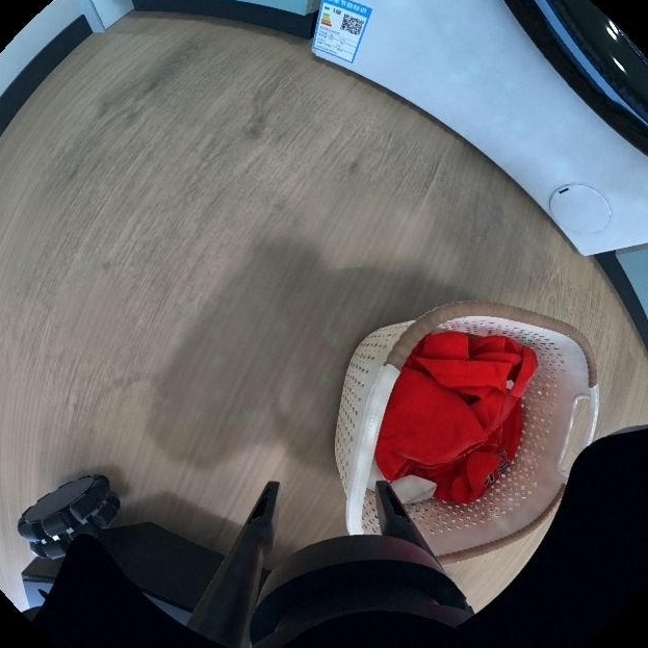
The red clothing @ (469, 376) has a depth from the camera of 256 mm.
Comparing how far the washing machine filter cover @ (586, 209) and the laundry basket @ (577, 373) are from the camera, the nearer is the laundry basket.
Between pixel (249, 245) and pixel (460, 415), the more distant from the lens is pixel (249, 245).
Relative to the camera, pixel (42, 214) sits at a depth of 245 mm.
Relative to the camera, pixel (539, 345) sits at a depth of 275 mm.
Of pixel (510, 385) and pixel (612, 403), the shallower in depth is pixel (510, 385).
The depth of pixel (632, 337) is 451 mm.
